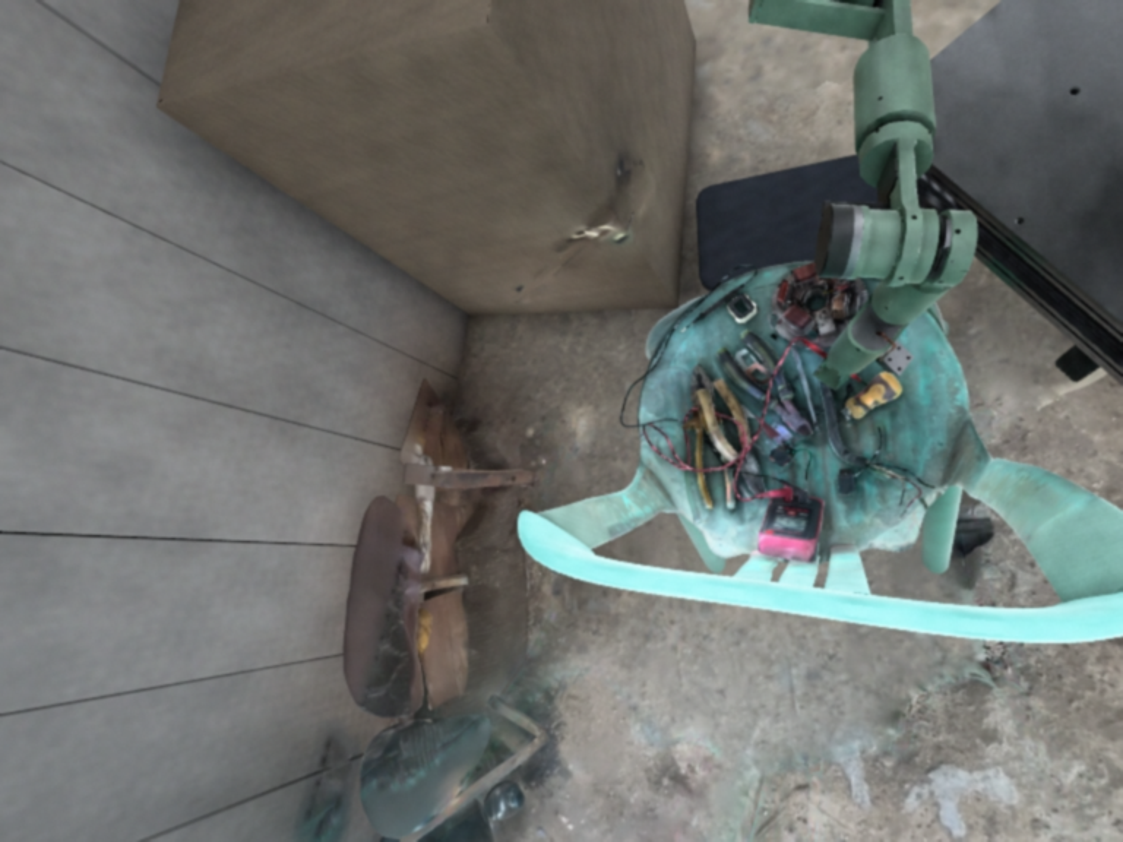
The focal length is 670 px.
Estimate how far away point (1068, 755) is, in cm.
103.7
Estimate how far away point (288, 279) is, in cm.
111.2
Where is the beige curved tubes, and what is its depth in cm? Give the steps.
Pixel: (705, 417)
Endpoints: (697, 391), (733, 459)
Size in the image = √((733 − 697)² + (459 − 391)²) = 77 px
Real size ≈ 10.4 cm
Distance = focal length × real size / size in the image = 670 × 10.4 / 77 = 90.5 cm
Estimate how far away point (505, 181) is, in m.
0.993
